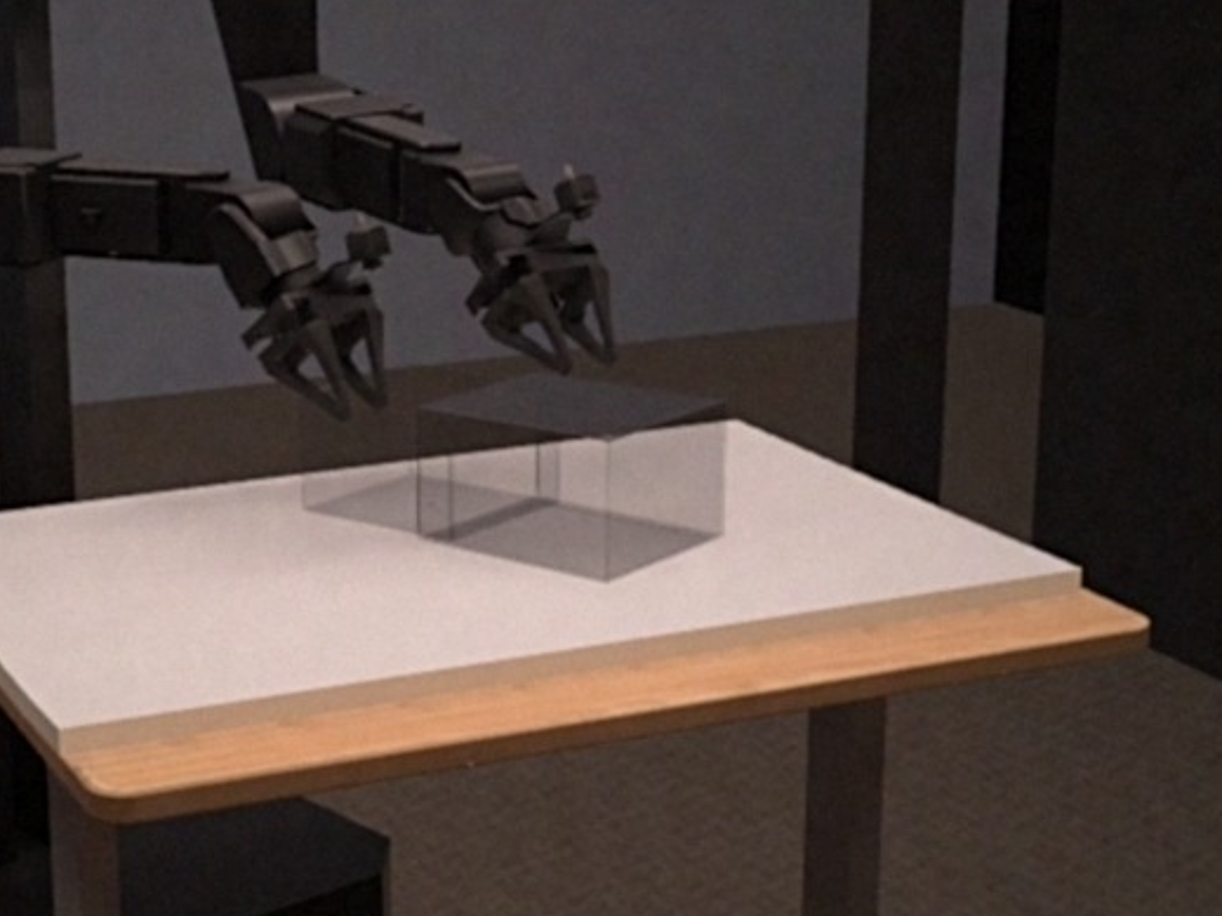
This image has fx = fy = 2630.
Input: Width across the clear plastic case at (526, 502), please. I need it in feet.
Output: 0.8
Input: What's the distance to the clear plastic case at (526, 502) from the camera position in feet?
Output: 6.5
